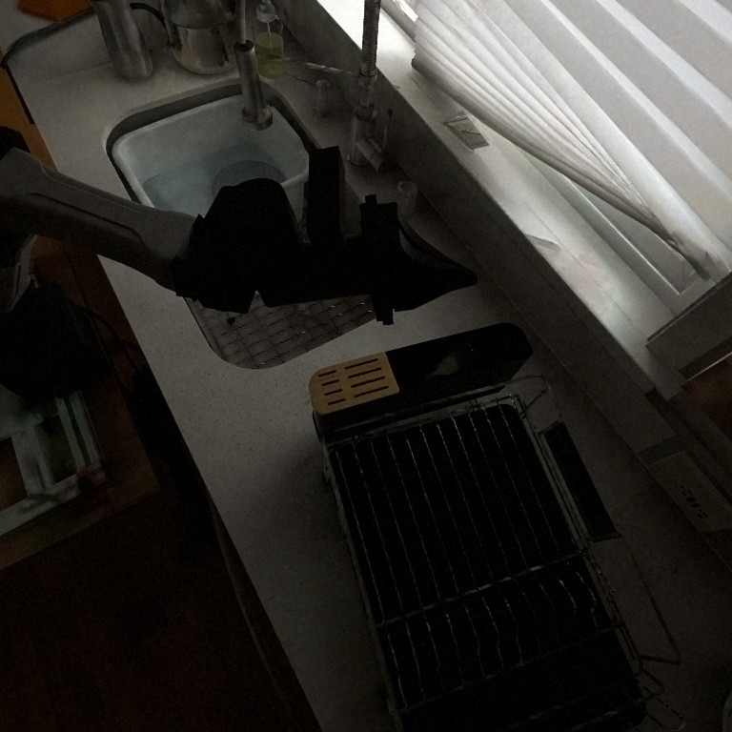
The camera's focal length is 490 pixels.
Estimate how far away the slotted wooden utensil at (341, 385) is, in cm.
62.8
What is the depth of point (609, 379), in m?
0.788
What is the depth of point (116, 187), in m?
0.963
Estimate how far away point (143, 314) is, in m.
0.848
